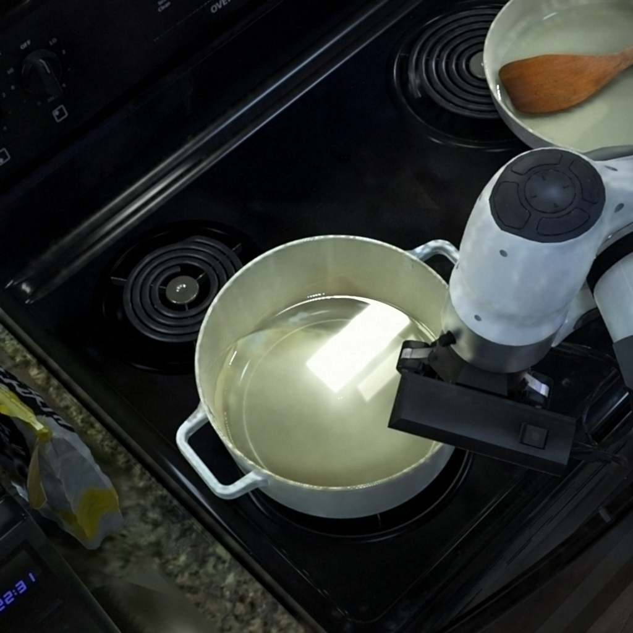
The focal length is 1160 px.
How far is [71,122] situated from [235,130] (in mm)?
239

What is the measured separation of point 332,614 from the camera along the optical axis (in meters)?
1.027

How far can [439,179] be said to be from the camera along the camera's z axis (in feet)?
4.217

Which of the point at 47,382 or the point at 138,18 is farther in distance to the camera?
the point at 47,382

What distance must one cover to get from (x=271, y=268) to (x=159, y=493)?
269 mm

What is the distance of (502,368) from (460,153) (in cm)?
49.7

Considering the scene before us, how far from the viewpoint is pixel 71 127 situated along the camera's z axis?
3.845 ft

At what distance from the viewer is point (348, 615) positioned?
103.0 cm

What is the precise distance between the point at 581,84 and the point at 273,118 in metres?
0.352

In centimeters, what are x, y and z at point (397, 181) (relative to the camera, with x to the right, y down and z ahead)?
(9.0, -15.0, 129.0)

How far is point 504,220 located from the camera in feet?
2.399

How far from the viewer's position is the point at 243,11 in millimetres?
1253

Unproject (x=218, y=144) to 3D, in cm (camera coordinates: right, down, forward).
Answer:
(-11.3, -19.8, 134.3)

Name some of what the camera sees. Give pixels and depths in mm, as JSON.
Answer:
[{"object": "wooden spatula", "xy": [593, 70], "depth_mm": 1306}, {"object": "white pot", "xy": [275, 382], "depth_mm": 1090}, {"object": "burner knob", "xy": [39, 62], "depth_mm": 1092}]

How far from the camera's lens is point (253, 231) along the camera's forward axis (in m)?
1.272

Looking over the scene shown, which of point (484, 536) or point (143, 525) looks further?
point (143, 525)

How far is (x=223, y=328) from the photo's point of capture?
1.066 m

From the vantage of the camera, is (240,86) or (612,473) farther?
(240,86)
